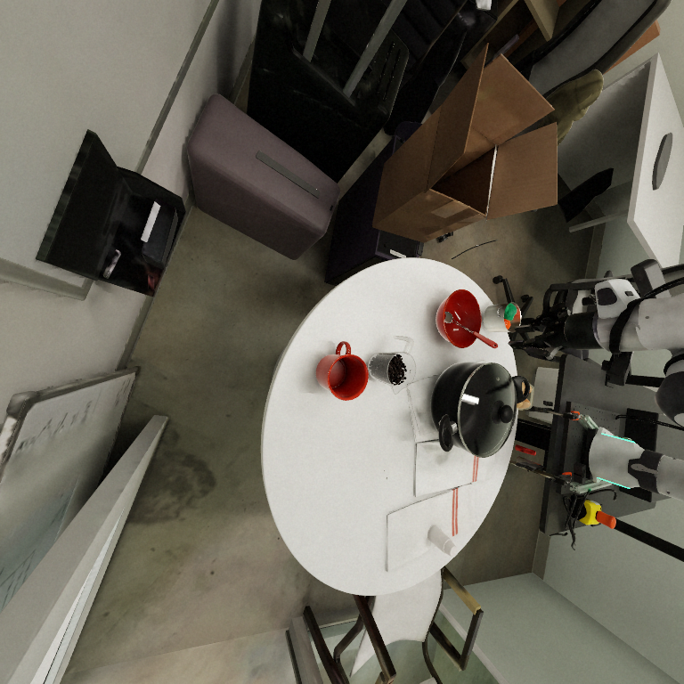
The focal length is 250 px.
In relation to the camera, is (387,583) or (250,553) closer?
(387,583)

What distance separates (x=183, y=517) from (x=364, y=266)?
1.280 metres

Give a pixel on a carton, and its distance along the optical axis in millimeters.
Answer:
[447,143], 557 millimeters

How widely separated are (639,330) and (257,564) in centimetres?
159.0

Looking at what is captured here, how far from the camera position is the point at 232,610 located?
1.121m

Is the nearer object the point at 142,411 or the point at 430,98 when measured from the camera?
the point at 142,411

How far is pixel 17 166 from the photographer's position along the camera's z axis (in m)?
0.274

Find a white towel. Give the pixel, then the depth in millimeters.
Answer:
[406, 540], 652 millimeters

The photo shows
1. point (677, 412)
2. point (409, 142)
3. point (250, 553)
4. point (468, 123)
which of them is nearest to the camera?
point (677, 412)

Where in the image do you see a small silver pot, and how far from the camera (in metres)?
[493,313], 0.762 metres

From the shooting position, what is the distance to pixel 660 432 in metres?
1.030

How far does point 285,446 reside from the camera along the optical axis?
0.503 meters

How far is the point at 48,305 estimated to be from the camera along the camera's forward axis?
421 millimetres

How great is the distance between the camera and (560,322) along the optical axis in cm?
51.7

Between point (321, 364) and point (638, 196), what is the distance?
2.157 meters

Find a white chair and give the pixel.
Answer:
(411, 622)

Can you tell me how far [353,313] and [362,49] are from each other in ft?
2.304

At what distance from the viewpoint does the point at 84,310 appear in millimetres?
532

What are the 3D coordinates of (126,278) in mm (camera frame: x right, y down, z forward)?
(-438, -130, 500)

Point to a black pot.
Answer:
[451,387]

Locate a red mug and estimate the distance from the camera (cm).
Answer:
(350,383), 53.5 cm

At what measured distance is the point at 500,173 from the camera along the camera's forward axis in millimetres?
721

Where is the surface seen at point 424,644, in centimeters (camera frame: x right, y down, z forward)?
(39.5, 145.0, 117.7)
